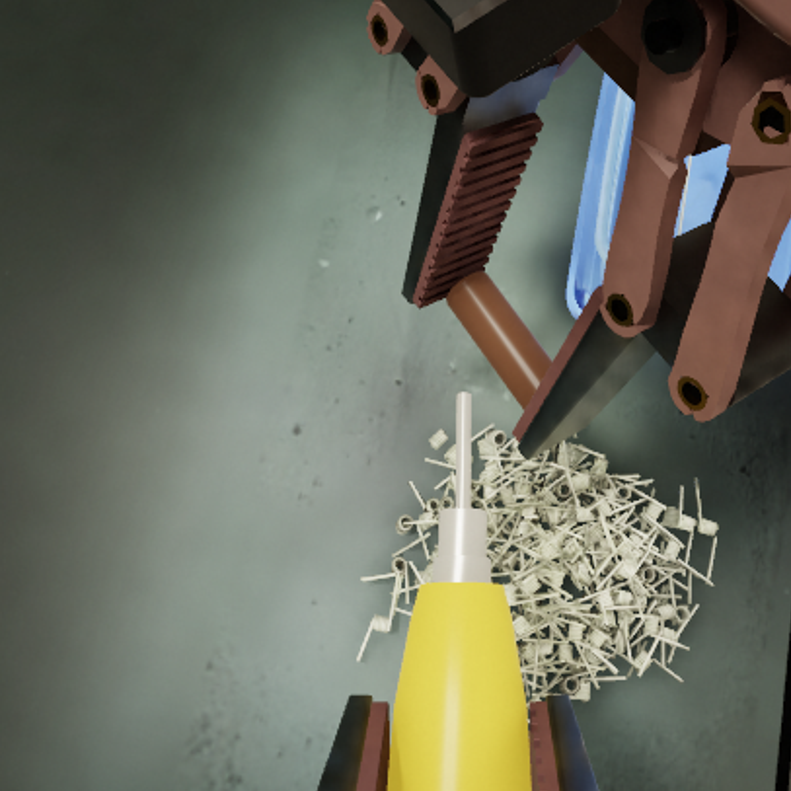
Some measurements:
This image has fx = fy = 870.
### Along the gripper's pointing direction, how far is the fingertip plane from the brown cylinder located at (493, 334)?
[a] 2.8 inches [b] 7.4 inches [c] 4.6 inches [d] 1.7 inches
[a] 2.8 inches

